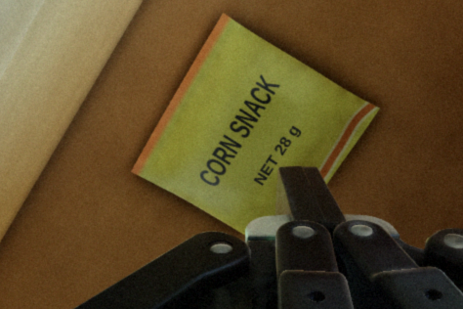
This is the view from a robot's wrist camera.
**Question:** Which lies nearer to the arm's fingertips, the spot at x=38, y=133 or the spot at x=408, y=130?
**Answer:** spot at x=38, y=133

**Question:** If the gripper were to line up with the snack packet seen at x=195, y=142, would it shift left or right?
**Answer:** left

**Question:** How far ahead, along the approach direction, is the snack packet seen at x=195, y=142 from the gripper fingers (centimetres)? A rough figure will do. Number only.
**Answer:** 21

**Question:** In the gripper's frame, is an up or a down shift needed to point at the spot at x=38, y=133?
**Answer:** down

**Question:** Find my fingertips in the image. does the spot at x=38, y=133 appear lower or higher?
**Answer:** higher

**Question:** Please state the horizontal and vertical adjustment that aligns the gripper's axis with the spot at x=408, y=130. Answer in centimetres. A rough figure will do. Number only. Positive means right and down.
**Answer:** [12, 6]

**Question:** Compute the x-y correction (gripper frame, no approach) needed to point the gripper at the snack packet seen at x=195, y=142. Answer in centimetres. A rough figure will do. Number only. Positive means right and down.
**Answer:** [-3, 6]

